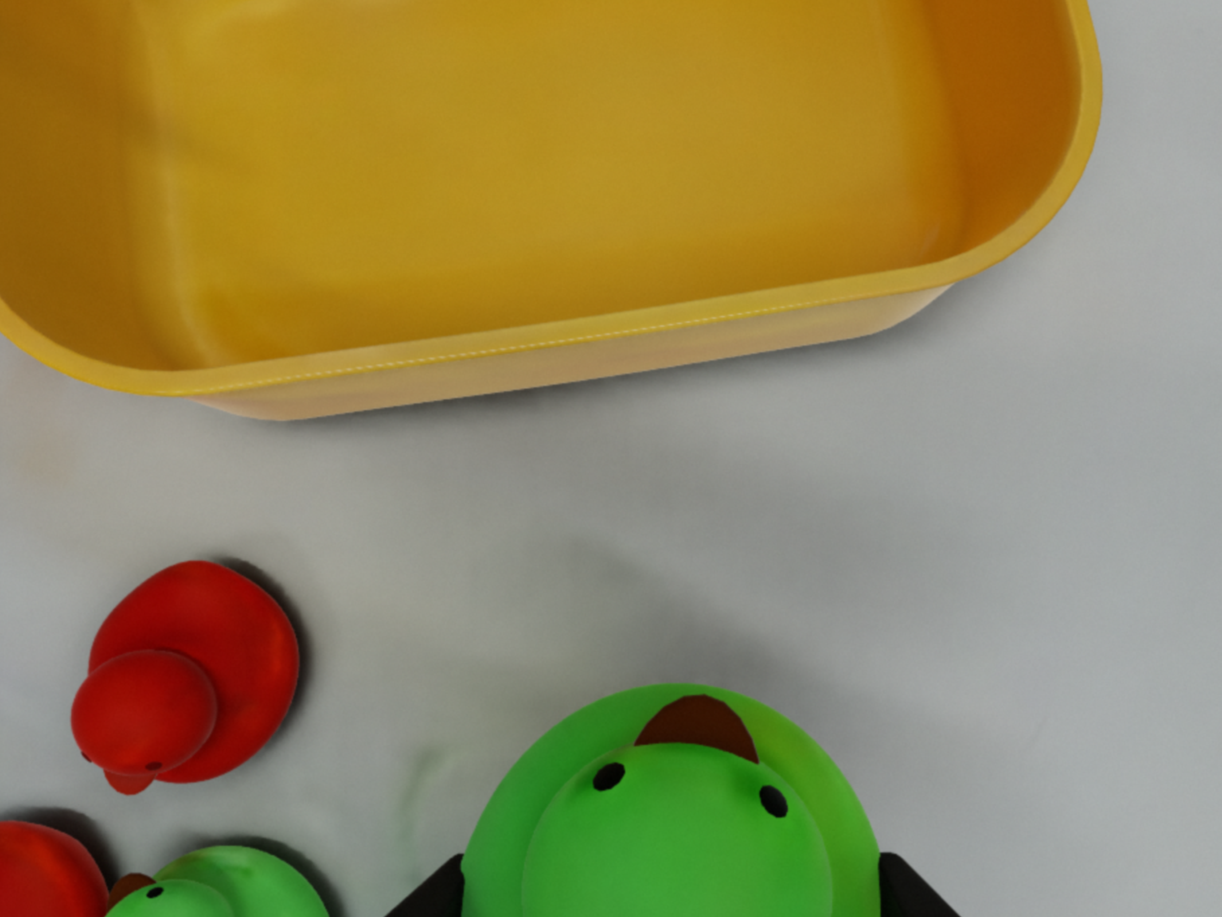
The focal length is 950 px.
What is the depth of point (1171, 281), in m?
0.265
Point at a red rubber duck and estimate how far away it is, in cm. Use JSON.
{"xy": [157, 707], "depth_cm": 20.0}
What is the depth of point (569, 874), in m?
0.078
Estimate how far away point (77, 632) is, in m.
0.242
